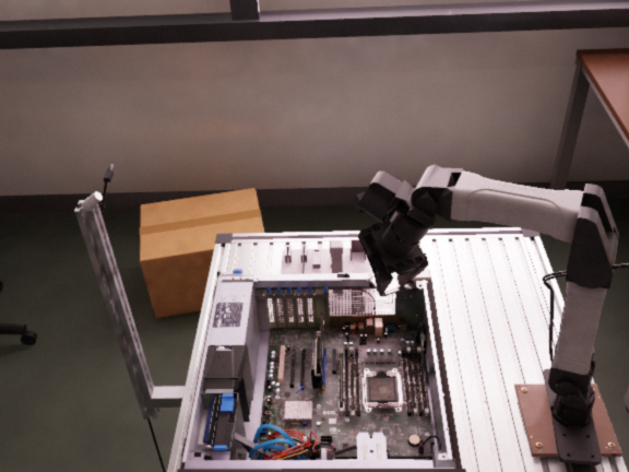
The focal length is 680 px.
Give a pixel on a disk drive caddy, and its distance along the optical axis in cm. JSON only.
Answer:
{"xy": [221, 434], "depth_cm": 106.6}

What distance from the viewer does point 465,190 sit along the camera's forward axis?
101.4 centimetres

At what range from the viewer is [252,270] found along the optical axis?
1.63 metres

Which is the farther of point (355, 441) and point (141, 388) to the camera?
point (141, 388)

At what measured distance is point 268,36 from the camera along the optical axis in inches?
98.81

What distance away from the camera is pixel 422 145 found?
2.92m

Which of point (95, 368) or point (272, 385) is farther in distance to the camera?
point (95, 368)

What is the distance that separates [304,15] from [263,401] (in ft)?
5.41

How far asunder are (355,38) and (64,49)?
113.8 centimetres

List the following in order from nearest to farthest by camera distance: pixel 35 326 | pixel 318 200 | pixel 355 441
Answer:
pixel 355 441, pixel 35 326, pixel 318 200

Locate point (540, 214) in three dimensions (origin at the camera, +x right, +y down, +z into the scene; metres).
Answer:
(0.326, -0.031, 0.986)

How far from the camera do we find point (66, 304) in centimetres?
270.6

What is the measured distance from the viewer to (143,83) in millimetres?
2755

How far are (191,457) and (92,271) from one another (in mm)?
1959

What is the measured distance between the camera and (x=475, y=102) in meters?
2.78

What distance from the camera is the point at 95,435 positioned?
223.4 cm

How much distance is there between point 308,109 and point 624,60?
1.20m

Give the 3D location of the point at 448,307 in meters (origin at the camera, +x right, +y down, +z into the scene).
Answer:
(0.294, 0.157, 1.495)
